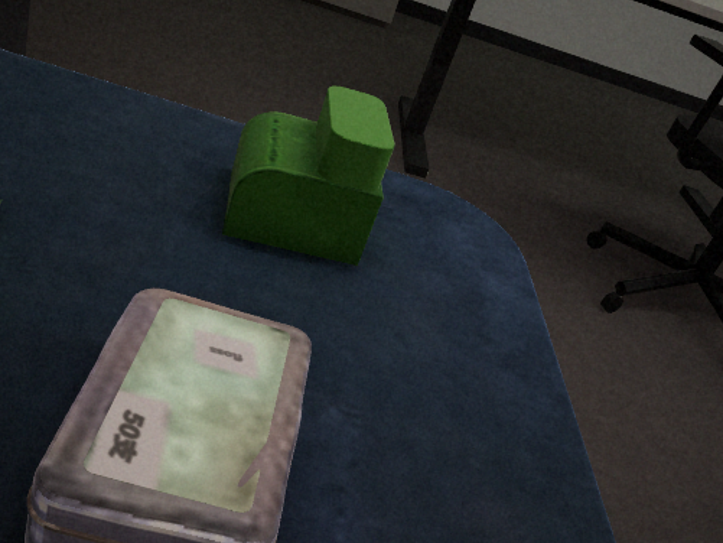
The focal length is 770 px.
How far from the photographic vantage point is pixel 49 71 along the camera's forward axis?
41.9cm

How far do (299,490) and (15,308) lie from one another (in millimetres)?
117

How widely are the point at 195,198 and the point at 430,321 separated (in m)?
0.12

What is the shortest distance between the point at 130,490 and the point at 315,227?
0.582 feet

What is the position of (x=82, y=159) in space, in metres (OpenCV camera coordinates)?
(-0.129, -0.052, 0.355)

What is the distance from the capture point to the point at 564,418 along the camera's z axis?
31.0cm

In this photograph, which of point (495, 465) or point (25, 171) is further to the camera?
point (25, 171)

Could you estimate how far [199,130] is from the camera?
1.371 ft

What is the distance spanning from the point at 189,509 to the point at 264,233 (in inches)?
6.85

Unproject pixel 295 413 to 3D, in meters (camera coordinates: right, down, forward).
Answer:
(-0.019, 0.041, 0.221)

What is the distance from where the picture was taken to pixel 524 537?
250mm

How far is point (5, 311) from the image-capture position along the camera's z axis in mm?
260

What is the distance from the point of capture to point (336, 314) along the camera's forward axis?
0.32 m

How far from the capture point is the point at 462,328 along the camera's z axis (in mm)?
340

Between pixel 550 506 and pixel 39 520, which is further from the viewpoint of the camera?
pixel 550 506

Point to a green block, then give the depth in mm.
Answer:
(326, 189), 331 mm

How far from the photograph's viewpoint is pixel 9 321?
0.26 meters
